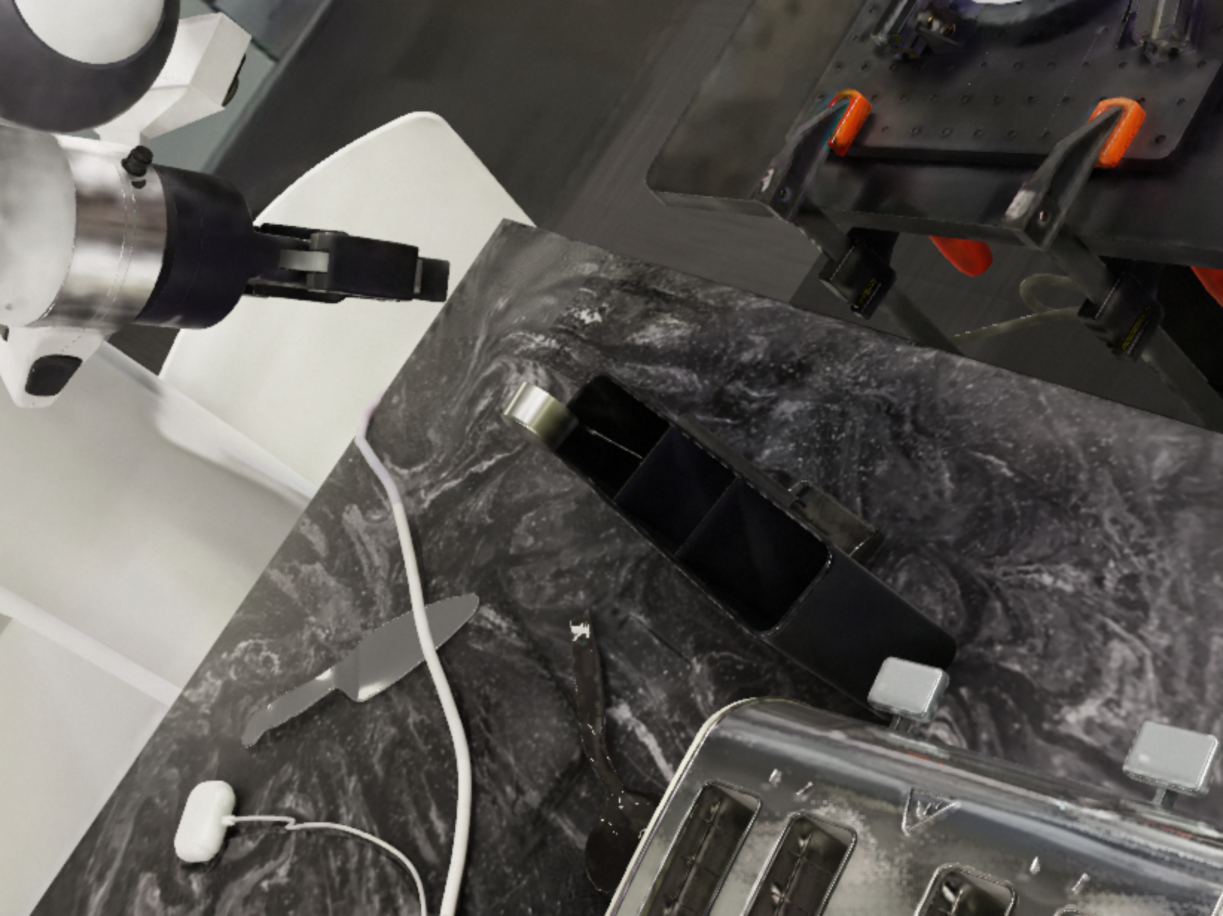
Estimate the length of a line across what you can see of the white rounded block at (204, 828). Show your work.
Physical size ≈ 6.1 cm
Edge pixels: (194, 862), (221, 780)
Size in pixels = sqrt((221 - 194)^2 + (862 - 780)^2) = 86 px
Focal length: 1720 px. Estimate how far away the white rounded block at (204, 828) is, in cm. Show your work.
Depth = focal length * physical size / size in pixels = 1720 * 6.1 / 86 = 122.0 cm
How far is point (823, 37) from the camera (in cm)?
124.7
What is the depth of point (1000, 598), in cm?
88.4
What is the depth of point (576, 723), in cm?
106.0
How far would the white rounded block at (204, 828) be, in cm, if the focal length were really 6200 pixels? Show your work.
Depth = focal length * physical size / size in pixels = 6200 * 6.1 / 86 = 439.8 cm
